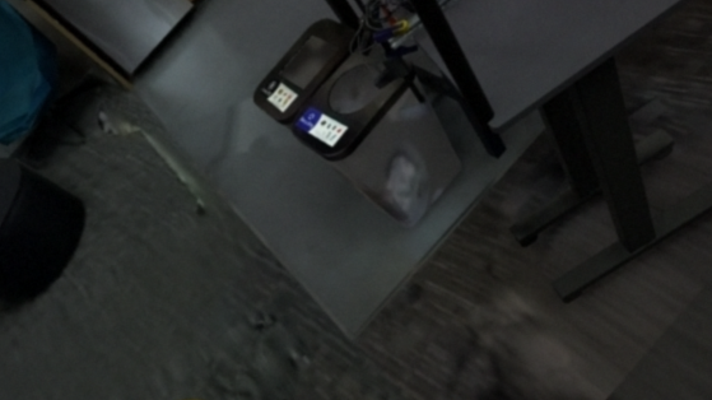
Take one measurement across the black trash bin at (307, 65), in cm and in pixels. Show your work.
True span ~ 39.8 cm
Opposite edges: (266, 113), (343, 25)
Span in the image = sqrt((343 - 266)**2 + (113 - 25)**2) = 117 px
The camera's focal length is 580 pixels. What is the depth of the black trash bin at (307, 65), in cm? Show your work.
Depth = focal length * true span / span in the image = 580 * 39.8 / 117 = 197.3 cm
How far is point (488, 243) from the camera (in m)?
1.938
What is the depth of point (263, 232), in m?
2.516
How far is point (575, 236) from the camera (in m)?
1.800
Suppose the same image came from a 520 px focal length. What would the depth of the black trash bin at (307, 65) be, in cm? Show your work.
Depth = focal length * true span / span in the image = 520 * 39.8 / 117 = 176.9 cm
